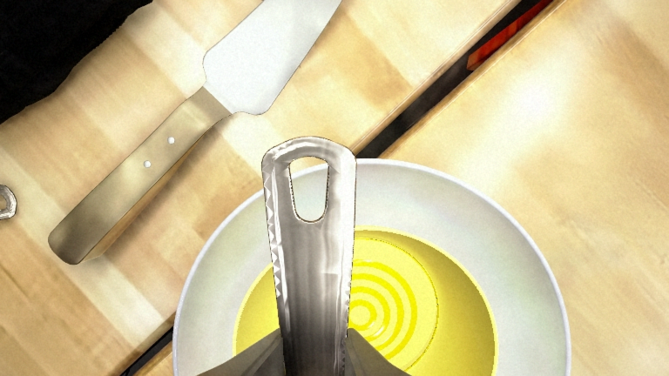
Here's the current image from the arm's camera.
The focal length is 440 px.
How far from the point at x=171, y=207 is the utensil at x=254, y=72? Close to 9.7 cm.
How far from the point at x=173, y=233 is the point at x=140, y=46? Close to 11.6 cm.
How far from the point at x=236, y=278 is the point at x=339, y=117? Close to 11.2 cm.
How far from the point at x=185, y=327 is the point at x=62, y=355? Close to 13.6 cm.
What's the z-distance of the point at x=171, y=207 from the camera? It's roughly 27.0 cm from the lens.
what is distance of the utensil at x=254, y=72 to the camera Around 26.3 cm.
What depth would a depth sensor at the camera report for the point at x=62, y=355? That's 27.5 cm.
